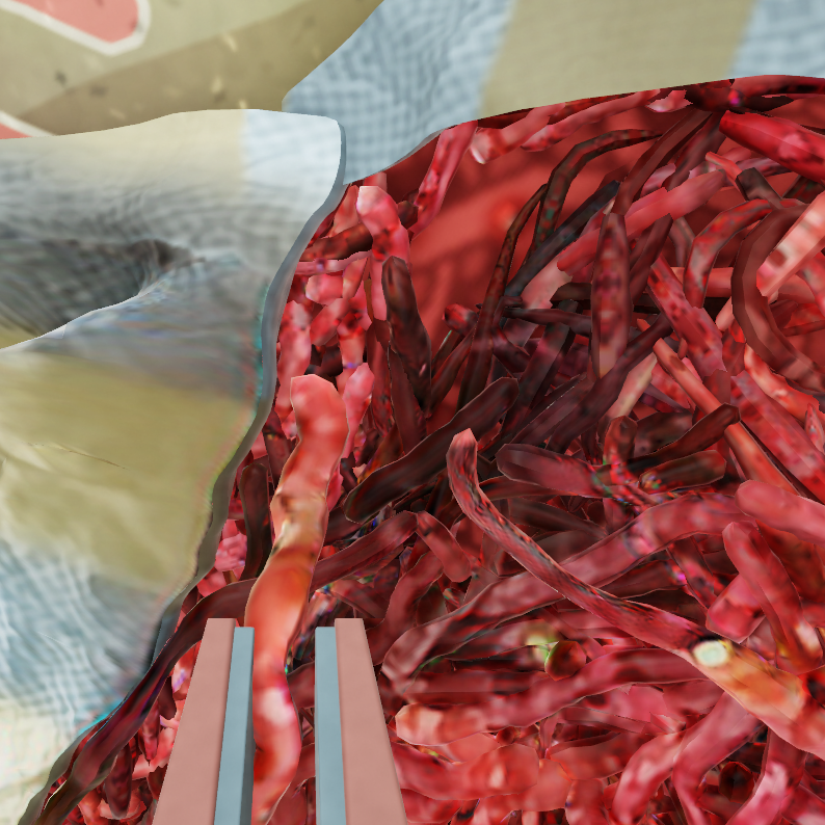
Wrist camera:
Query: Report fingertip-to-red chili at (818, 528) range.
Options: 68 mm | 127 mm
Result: 127 mm
